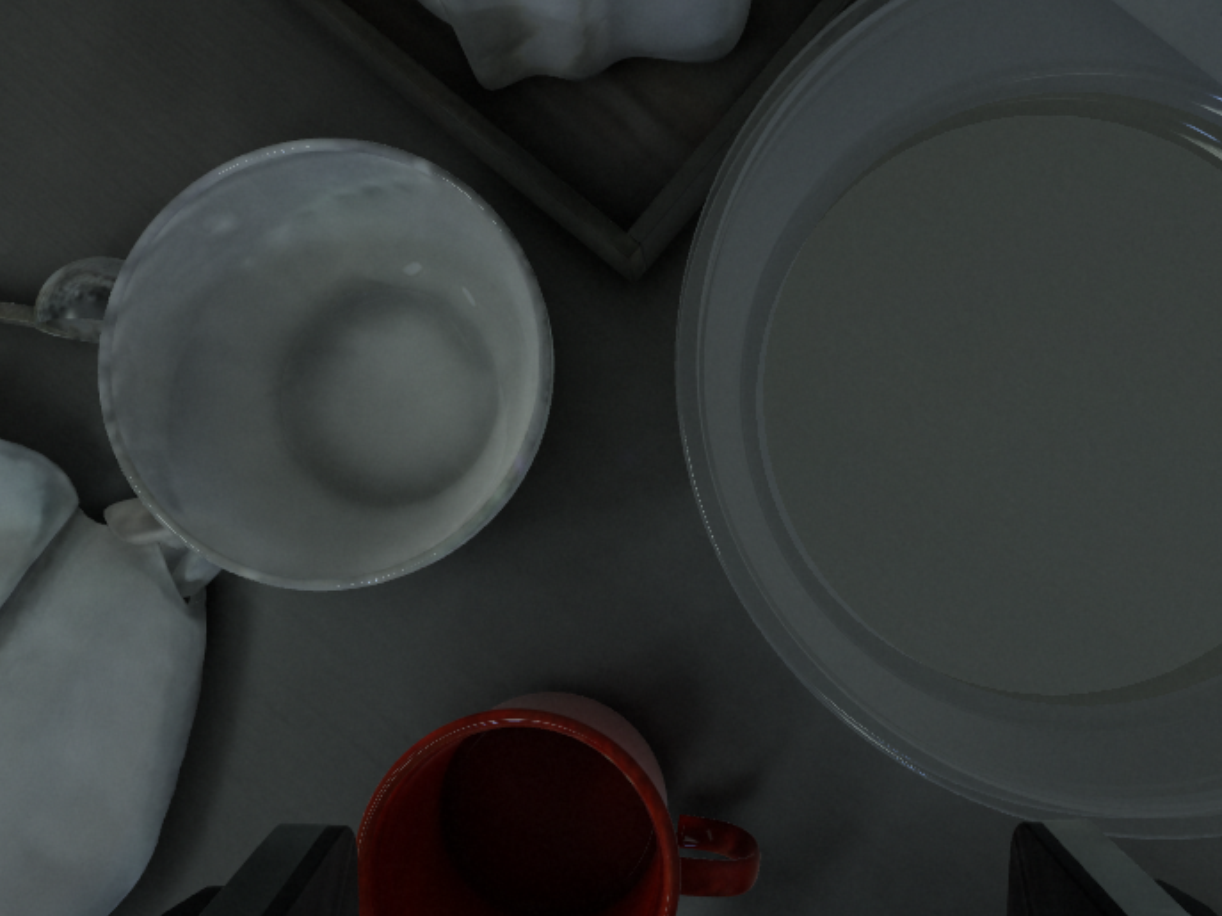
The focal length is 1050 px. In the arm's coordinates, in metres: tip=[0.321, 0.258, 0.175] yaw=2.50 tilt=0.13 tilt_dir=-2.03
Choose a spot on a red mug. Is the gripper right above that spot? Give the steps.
Red mug: pixel (536, 824)
Going straight down, the gripper lands at: (687, 652)
Offset right in the image ≈ -0.053 m
Offset up in the image ≈ -0.059 m
Image right, in the arm's axes = (cos(yaw), sin(yaw)) = (cos(2.50), sin(2.50)) = (-0.801, 0.598)
Image up, in the arm's axes = (-sin(yaw), cos(yaw)) = (-0.598, -0.801)
Move = offset right × image right + offset up × image up = -0.053 × (-0.801, 0.598) + (-0.059) × (-0.598, -0.801) = (0.078, 0.016) m
Target = tip + move = (0.321, 0.258) + (0.078, 0.016) = (0.399, 0.274) m
Distance to move = √(0.078² + 0.016²) = 0.080 m
Lined up (within 0.02 m)? 0.080 ≥ 0.02, so no
